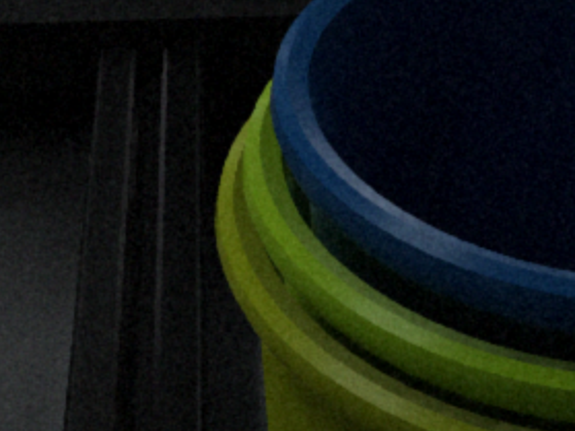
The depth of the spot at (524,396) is 13 centimetres.
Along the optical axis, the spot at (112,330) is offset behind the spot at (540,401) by 9 centimetres.
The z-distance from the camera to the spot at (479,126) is 19 centimetres.
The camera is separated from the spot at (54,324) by 25 centimetres.
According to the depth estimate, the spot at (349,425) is 15 centimetres from the camera.
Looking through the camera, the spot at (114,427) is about 20 centimetres away.
